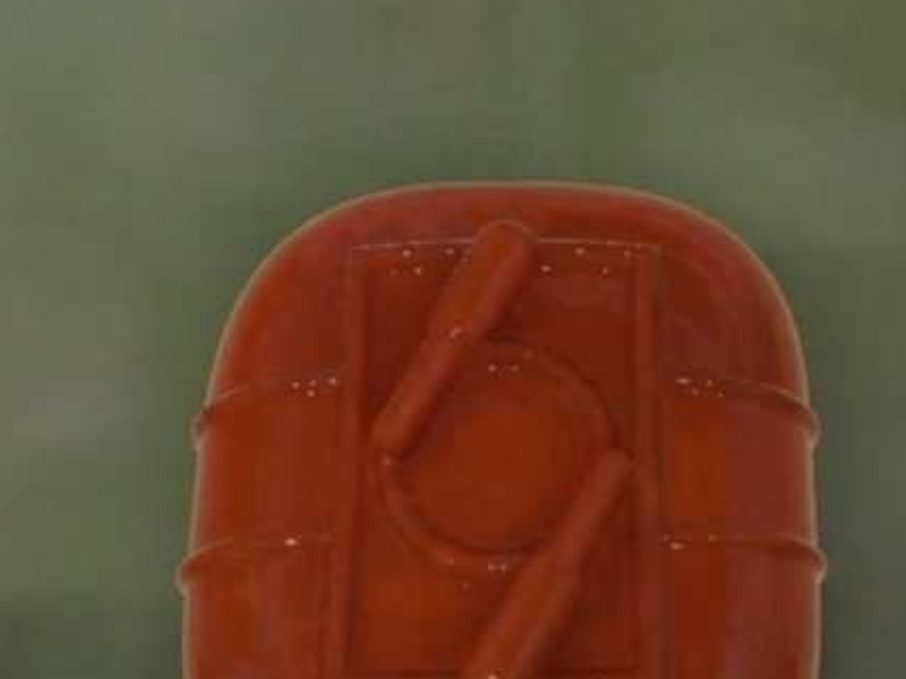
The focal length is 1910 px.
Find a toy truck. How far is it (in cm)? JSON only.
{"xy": [584, 599], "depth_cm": 7.1}
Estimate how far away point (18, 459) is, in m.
0.112
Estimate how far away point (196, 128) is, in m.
0.121
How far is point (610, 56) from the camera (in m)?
0.124
